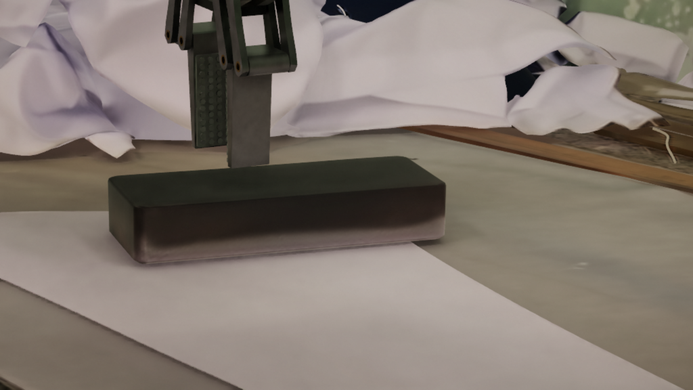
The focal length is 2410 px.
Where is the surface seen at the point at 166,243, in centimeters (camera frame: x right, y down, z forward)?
(-9.8, 2.6, 131.3)

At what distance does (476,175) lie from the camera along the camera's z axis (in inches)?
60.02

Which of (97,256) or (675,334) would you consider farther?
(97,256)

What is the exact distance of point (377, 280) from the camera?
1.294 m

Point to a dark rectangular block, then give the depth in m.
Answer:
[296, 200], 1.333 m

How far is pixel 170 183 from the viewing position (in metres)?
1.355

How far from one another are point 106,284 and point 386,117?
15.61 inches

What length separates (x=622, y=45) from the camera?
1768mm

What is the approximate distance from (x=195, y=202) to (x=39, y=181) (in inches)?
8.20

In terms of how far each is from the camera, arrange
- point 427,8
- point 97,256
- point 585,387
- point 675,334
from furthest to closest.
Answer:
1. point 427,8
2. point 97,256
3. point 675,334
4. point 585,387

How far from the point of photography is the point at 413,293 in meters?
1.272

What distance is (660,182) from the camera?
59.37 inches

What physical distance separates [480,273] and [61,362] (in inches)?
10.37

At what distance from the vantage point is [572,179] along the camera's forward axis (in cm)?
151.6

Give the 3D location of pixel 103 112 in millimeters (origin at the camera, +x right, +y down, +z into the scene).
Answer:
(-161, -55, 1598)

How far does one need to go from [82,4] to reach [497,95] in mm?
293

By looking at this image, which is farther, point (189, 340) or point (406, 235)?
point (406, 235)

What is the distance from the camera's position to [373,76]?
1642 mm
